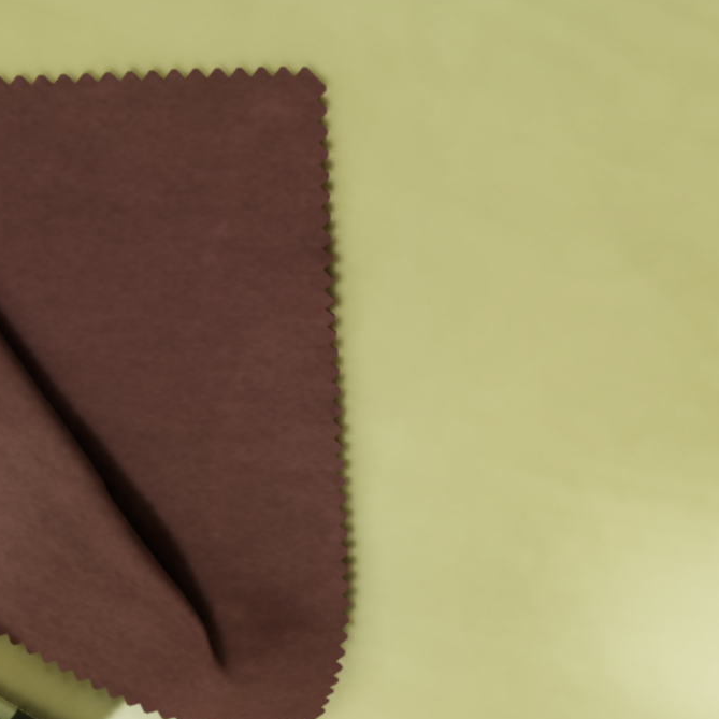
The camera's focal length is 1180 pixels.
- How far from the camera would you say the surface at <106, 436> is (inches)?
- ~9.8 inches
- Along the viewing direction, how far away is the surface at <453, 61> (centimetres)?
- ~22.4 centimetres
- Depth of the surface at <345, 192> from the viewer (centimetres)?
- ~23.2 centimetres
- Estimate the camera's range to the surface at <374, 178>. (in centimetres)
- ~23.1 centimetres
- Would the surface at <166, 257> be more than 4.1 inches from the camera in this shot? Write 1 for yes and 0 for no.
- 1
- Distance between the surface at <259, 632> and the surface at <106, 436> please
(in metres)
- ~0.053 metres
